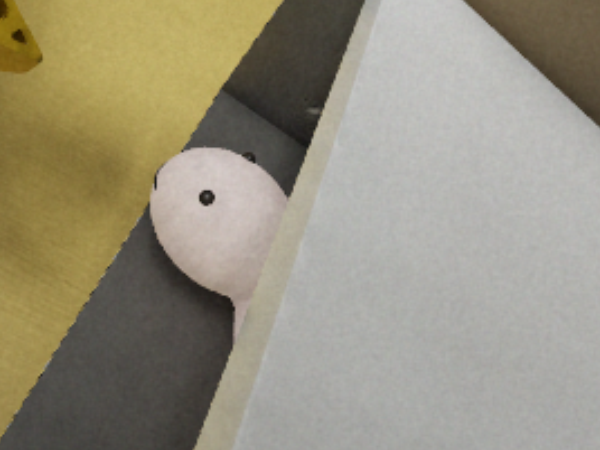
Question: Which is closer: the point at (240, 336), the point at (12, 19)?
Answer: The point at (240, 336).

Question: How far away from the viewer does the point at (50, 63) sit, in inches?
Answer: 18.6 inches.

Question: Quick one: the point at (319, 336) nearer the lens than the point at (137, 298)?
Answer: Yes.

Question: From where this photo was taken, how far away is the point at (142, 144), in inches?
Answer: 19.4 inches.

